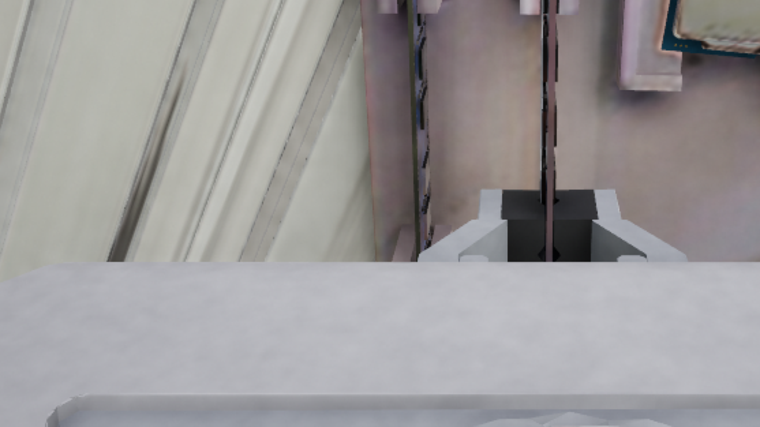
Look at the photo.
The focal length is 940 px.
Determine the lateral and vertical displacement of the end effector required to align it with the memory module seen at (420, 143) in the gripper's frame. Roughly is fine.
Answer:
3cm left / 0cm up.
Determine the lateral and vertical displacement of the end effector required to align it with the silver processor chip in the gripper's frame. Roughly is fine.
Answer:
5cm right / 3cm up.
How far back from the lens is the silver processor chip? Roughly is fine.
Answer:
Roughly 25cm.
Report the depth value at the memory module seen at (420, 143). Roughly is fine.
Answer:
Roughly 26cm.
